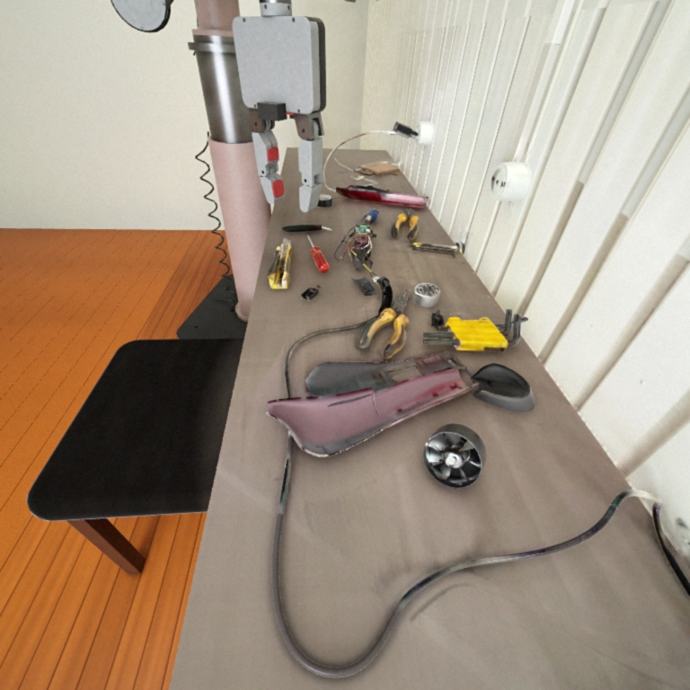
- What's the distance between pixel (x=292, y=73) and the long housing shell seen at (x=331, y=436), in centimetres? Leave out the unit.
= 53.3
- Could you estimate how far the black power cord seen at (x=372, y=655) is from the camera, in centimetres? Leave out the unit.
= 23.4
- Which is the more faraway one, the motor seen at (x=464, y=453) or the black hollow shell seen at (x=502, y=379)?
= black hollow shell
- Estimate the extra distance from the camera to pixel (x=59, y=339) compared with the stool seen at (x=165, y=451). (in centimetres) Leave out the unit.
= 88.2
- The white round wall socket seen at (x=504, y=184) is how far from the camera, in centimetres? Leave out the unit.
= 50.2
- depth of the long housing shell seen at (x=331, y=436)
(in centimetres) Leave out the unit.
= 36.8
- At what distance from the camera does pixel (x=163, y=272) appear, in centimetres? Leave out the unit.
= 202.3
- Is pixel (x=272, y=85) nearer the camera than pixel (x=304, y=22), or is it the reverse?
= pixel (x=304, y=22)
